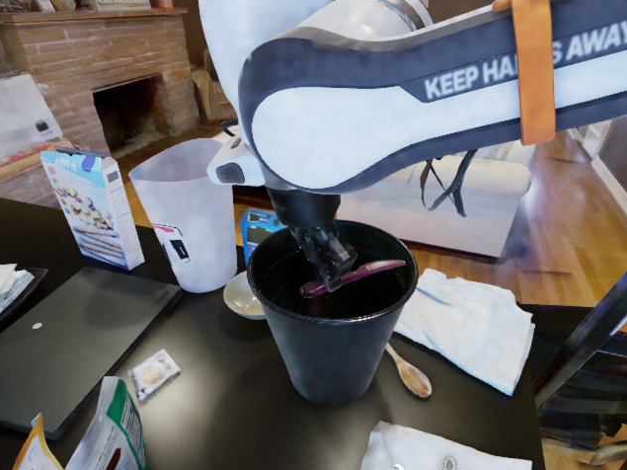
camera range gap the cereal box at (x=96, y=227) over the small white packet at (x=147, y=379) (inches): 10.2
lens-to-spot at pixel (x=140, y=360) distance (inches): 31.0
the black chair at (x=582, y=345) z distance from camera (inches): 27.5
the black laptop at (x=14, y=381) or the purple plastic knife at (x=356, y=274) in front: purple plastic knife
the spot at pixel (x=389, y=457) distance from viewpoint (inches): 22.8
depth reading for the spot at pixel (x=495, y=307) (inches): 33.1
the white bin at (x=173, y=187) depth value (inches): 29.7
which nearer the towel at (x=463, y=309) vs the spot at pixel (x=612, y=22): spot at pixel (x=612, y=22)
